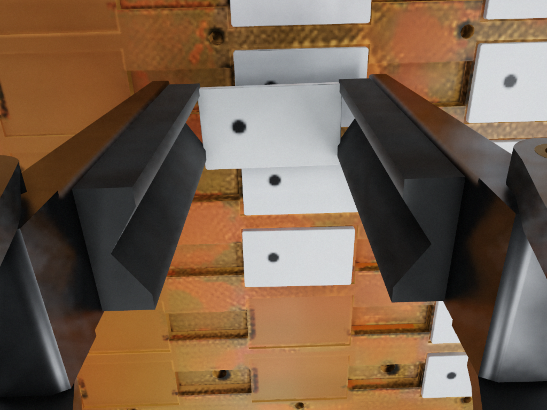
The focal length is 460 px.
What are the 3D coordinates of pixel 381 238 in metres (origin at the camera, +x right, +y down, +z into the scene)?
(0.017, 0.005, 0.074)

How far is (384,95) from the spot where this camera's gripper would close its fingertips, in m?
0.031

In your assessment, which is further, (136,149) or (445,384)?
(445,384)

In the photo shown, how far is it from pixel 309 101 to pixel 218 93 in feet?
0.072

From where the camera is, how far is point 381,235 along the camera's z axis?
0.074 meters

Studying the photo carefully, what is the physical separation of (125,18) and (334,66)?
0.179 ft

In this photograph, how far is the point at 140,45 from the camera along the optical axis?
118 millimetres

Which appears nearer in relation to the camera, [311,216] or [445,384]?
[311,216]

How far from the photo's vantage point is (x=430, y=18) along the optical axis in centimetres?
11.7

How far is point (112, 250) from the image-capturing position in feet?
0.200

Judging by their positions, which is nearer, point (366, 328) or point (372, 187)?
point (372, 187)

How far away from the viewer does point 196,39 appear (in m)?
0.118

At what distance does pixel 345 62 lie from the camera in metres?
0.120

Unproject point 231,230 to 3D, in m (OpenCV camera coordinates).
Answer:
(-0.013, 0.008, 0.142)

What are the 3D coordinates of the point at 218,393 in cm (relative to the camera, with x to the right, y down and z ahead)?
(-2.1, 7.1, 17.3)

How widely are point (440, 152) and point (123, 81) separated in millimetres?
90

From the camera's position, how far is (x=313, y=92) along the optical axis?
111 millimetres

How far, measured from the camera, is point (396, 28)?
4.63 inches

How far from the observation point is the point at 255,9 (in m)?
0.114

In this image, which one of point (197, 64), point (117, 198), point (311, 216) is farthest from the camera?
point (311, 216)

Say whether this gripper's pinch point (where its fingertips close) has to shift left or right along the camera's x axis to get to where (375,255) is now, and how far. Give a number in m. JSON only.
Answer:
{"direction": "right", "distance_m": 0.017}

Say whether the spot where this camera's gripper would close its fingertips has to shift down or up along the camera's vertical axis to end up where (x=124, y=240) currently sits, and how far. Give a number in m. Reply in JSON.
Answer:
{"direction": "down", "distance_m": 0.027}

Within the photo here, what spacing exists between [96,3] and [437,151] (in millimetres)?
94

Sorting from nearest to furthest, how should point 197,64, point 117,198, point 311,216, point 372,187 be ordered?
point 117,198
point 372,187
point 197,64
point 311,216

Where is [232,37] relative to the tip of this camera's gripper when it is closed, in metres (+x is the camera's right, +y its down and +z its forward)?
(-0.010, -0.021, 0.002)

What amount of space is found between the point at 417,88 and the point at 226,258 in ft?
0.259

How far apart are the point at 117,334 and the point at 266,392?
0.195 ft
